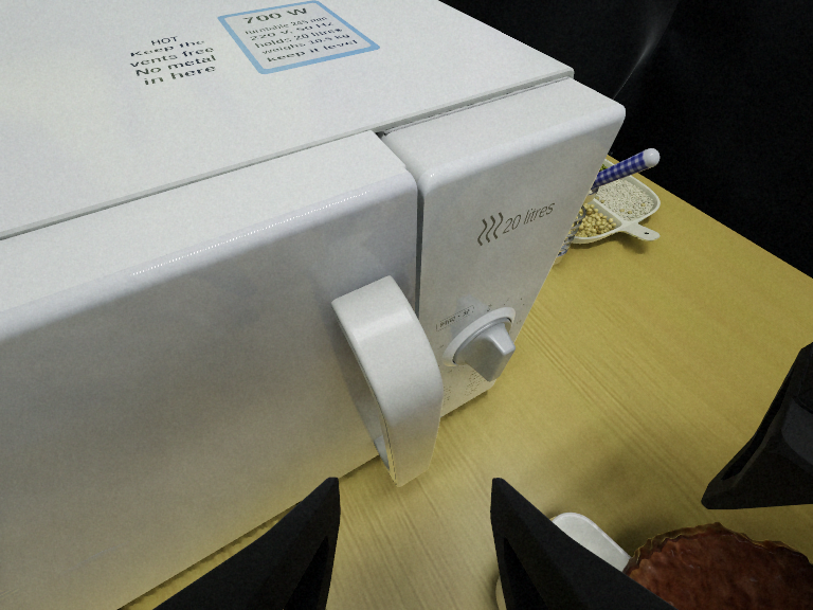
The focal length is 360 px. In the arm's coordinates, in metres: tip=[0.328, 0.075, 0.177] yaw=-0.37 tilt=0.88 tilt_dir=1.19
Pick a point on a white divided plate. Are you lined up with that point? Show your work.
White divided plate: pixel (652, 235)
Spot straight below the gripper: (411, 535)
Error right in the image ≈ 0.273 m
Error up in the image ≈ 0.286 m
Image right, in the arm's axes = (cos(yaw), sin(yaw)) = (cos(-0.37), sin(-0.37)) = (0.932, -0.362)
Image up, in the arm's axes = (-sin(yaw), cos(yaw)) = (0.362, 0.932)
Move = error right × image right + error up × image up = 0.273 × (0.932, -0.362) + 0.286 × (0.362, 0.932) = (0.358, 0.168) m
Goal = tip + move = (0.328, 0.075) + (0.358, 0.168) = (0.686, 0.243) m
Distance to move = √(0.358² + 0.168²) = 0.395 m
Lined up (within 0.02 m)? 0.395 ≥ 0.02, so no
